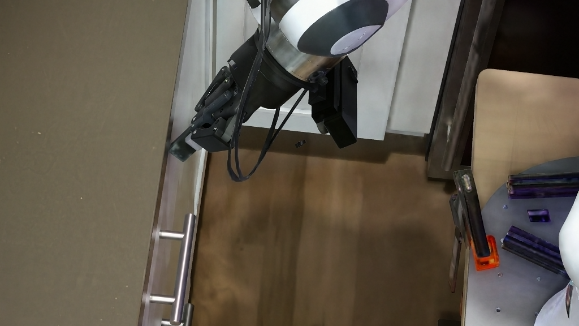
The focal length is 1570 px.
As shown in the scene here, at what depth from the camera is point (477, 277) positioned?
1.633 m

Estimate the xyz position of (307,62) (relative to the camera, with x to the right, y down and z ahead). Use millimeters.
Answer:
(18, -100, 1564)

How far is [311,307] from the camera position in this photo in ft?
8.262

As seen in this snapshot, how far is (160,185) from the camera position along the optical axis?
5.152ft

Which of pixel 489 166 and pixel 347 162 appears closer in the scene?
pixel 489 166

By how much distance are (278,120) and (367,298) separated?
322 mm

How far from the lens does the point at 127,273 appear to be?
150.5 cm

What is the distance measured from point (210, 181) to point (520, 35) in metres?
0.632

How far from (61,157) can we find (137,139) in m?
0.077

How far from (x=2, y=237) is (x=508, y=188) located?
0.535m

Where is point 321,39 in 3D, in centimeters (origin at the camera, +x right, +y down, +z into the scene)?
(3.0, -11.4, 145.0)

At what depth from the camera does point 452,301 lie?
253.4 centimetres

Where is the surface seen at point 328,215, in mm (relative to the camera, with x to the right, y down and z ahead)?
(64, 87, 2602)

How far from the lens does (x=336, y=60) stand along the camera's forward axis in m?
1.576

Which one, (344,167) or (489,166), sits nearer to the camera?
(489,166)

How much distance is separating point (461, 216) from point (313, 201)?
36.99 inches

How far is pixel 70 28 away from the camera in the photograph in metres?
1.642

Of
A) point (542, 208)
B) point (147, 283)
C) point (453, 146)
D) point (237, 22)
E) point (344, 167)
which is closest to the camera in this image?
point (147, 283)

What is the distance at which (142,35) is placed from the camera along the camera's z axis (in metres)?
1.641

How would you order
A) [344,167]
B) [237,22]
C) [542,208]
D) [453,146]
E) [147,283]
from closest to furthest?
[147,283] → [542,208] → [237,22] → [453,146] → [344,167]

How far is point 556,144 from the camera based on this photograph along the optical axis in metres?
1.727

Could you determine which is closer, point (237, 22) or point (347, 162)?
point (237, 22)

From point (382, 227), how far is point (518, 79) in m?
0.859
